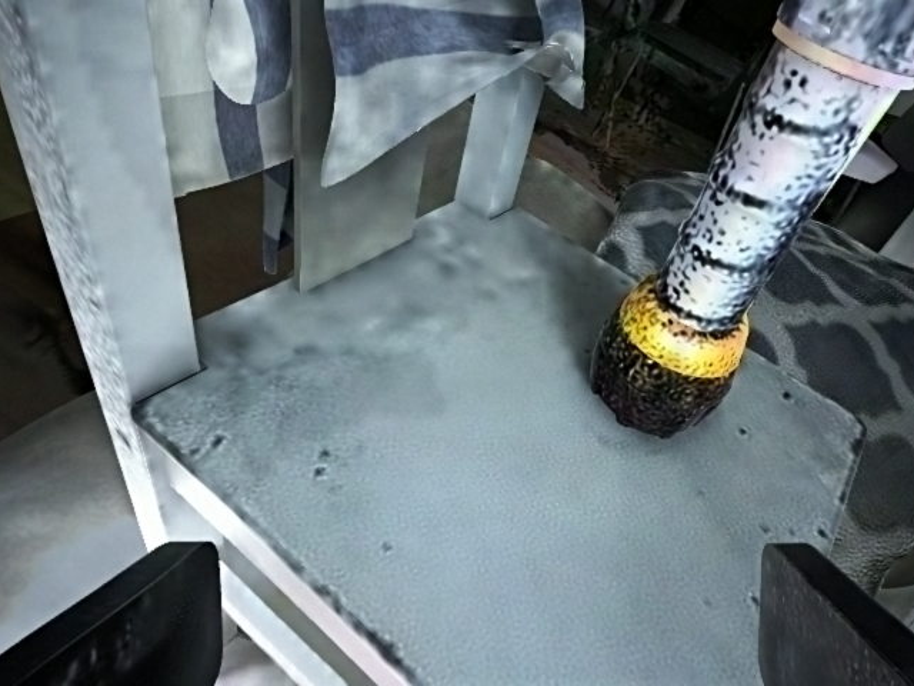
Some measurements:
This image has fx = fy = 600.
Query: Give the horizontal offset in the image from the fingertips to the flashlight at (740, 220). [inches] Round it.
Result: Something like 3 in right.
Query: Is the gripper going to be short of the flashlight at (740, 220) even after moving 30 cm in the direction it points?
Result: no
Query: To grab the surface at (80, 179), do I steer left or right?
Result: Left!
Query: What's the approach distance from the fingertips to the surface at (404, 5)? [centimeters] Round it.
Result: About 12 cm, forward only.
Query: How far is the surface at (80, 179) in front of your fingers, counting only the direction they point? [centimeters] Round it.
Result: Still 8 cm.
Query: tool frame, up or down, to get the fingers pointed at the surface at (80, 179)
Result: The gripper should go up.
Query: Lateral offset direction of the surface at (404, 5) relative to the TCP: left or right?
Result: I'm going with left.
